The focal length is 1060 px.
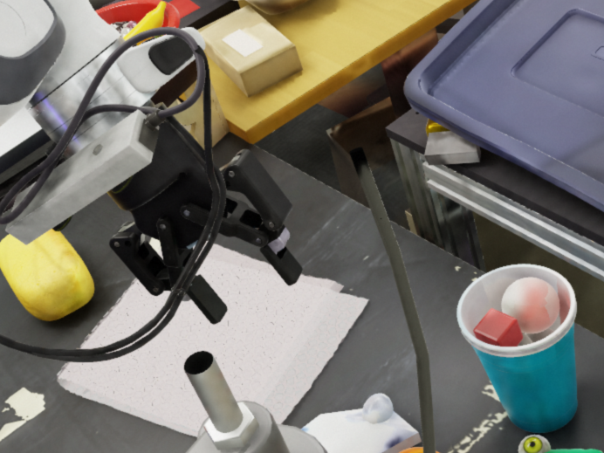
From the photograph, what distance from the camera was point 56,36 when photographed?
2.294 feet

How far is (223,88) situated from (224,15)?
147 millimetres

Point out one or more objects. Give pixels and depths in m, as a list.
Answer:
- yellow sponge [54, 269]: 1.166 m
- small tan cardboard box [271, 58]: 1.374 m
- teal cup [540, 403]: 0.865 m

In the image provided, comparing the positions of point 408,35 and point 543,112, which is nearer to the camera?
point 543,112

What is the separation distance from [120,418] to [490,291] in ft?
1.309

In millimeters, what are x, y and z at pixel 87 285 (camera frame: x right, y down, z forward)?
(-239, 66, 1176)

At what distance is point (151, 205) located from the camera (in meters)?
0.802

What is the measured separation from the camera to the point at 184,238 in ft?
2.656

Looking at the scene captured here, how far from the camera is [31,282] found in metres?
1.159

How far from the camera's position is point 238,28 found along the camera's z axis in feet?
4.782

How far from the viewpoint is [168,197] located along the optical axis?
0.794 meters

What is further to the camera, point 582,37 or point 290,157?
point 290,157

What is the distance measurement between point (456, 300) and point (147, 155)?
0.457 meters

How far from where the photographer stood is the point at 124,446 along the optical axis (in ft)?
3.346

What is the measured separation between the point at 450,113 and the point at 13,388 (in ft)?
1.778

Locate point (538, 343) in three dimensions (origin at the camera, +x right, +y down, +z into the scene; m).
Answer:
(0.179, 0.089, 0.807)

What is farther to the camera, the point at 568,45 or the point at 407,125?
the point at 407,125

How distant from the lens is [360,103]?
267.3 centimetres
